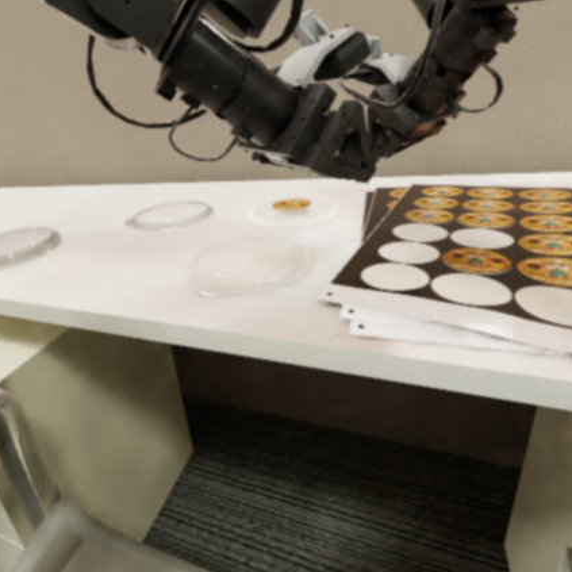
how far away is the clear plastic container lid @ (246, 257) from the black sticker sheets @ (357, 314)
A: 16.6 centimetres
B: 30.8 centimetres
Answer:
A
How far away from the viewer does the surface at (211, 361) sit?
A: 449.1 centimetres
B: 232.0 centimetres
C: 119.8 centimetres
Answer:
C
Camera-wise, the clear plastic container lid @ (246, 257) or the black sticker sheets @ (357, 314), which is closer?
A: the clear plastic container lid
B: the black sticker sheets
Answer:
B
